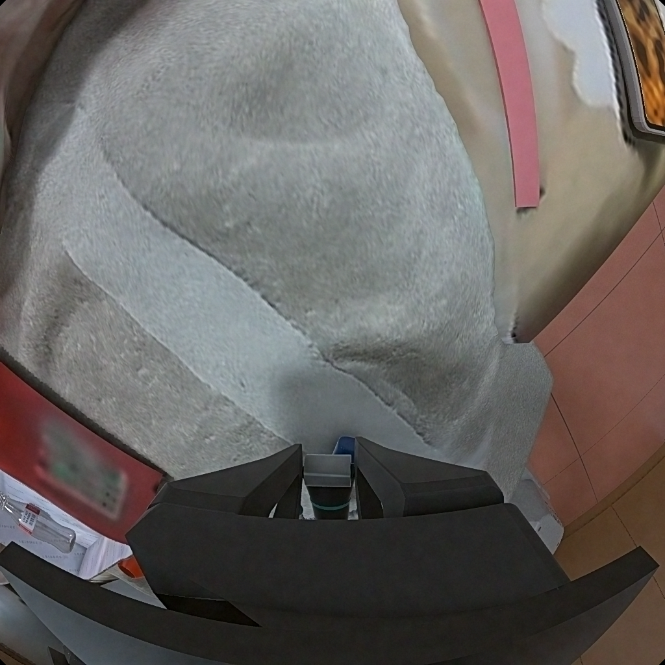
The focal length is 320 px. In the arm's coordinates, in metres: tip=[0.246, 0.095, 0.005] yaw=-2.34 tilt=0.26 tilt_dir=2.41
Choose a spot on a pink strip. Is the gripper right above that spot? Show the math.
Pink strip: at (518, 119)
Going straight down, the gripper lands at: (328, 407)
Gap right in the picture ≈ 0.088 m
Gap up in the picture ≈ 0.142 m
Picture right, in the arm's axes = (cos(yaw), sin(yaw)) = (cos(-2.34), sin(-2.34)) = (-0.696, -0.718)
Picture up, in the arm's axes = (-sin(yaw), cos(yaw)) = (0.718, -0.696)
Move = gap right * picture right + gap up * picture up = 0.088 * (-0.696, -0.718) + 0.142 * (0.718, -0.696) = (0.041, -0.162) m
Goal = tip + move = (0.246, 0.095) + (0.041, -0.162) = (0.287, -0.067) m
Length of the move = sqrt(0.041^2 + (-0.162)^2) = 0.167 m
Lined up (within 0.02 m)? 0.167 >= 0.02, so no
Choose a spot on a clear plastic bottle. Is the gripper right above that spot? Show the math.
Clear plastic bottle: at (27, 519)
Going straight down, the gripper lands at: (328, 407)
Gap right in the picture ≈ -0.305 m
Gap up in the picture ≈ -0.149 m
Picture right, in the arm's axes = (cos(yaw), sin(yaw)) = (cos(-2.34), sin(-2.34)) = (-0.696, -0.718)
Picture up, in the arm's axes = (-sin(yaw), cos(yaw)) = (0.718, -0.696)
Move = gap right * picture right + gap up * picture up = -0.305 * (-0.696, -0.718) + (-0.149) * (0.718, -0.696) = (0.105, 0.323) m
Goal = tip + move = (0.246, 0.095) + (0.105, 0.323) = (0.351, 0.418) m
Length of the move = sqrt(0.105^2 + 0.323^2) = 0.340 m
Lined up (within 0.02 m)? 0.340 >= 0.02, so no
